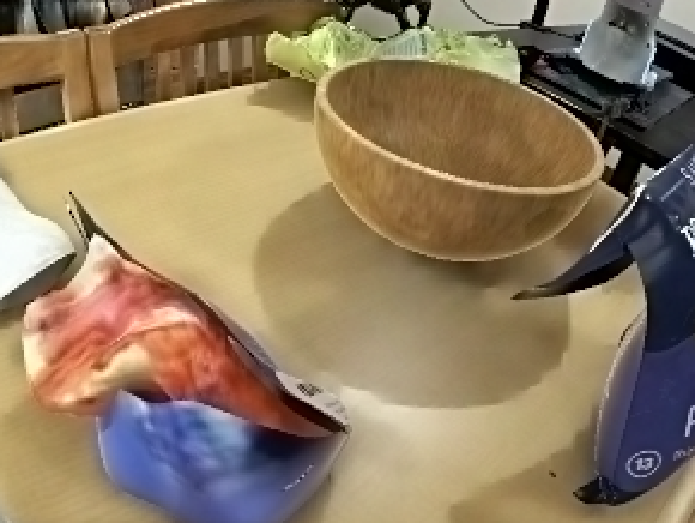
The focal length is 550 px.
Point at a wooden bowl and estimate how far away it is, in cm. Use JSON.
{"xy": [540, 164], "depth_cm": 57.5}
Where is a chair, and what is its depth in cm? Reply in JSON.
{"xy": [180, 34], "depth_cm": 73.1}
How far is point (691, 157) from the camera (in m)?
0.319
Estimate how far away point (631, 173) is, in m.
1.588
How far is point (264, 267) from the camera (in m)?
0.469
